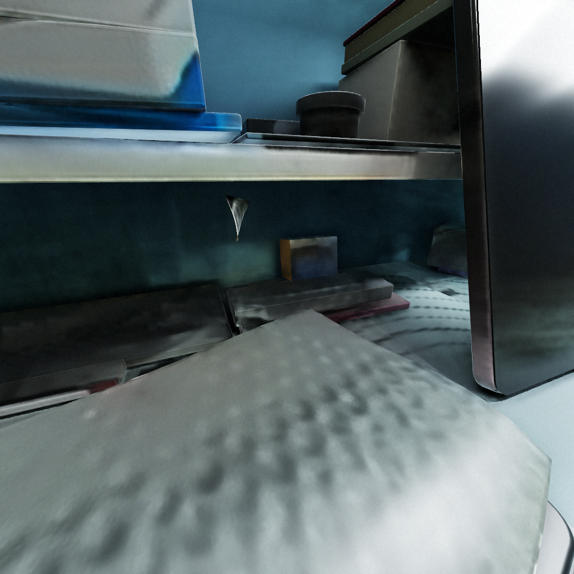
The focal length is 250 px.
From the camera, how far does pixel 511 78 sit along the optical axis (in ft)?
0.29

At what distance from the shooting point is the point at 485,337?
9.3 cm

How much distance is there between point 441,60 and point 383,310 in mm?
133

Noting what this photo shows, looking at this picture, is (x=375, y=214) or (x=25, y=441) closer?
(x=25, y=441)

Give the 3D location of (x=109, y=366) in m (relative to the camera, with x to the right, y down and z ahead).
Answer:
(-0.076, 0.034, 0.106)

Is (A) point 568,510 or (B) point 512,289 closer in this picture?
(A) point 568,510

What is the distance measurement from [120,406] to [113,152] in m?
0.07

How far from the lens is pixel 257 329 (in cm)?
10.3

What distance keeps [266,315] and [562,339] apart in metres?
0.13

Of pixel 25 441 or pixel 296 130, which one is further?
pixel 296 130

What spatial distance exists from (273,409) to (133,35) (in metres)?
0.10

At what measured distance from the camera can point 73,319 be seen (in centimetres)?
14.0

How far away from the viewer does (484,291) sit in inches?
3.57

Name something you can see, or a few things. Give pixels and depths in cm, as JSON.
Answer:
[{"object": "long flat grey box", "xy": [305, 290], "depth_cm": 15.1}, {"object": "flat rectangular box", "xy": [389, 306], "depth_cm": 15.4}]

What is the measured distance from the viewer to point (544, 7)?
91 mm

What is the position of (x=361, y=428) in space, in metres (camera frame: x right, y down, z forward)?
(0.018, 0.035, 0.061)

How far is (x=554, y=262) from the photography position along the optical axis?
3.95 inches

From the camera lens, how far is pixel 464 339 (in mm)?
133
